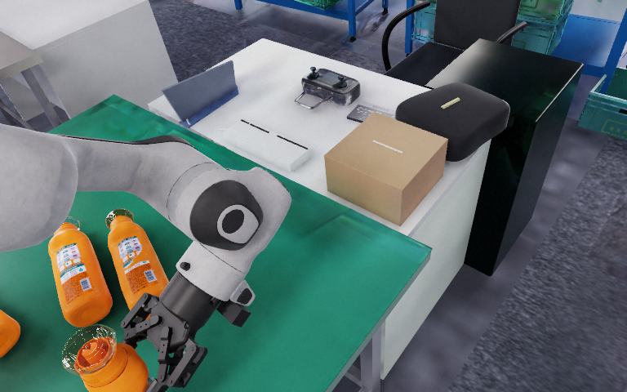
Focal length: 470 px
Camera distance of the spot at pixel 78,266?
~37.4 inches
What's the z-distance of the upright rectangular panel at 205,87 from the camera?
~55.7 inches
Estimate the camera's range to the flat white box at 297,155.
~48.6 inches
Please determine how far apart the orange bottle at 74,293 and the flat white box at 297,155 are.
~24.1 inches
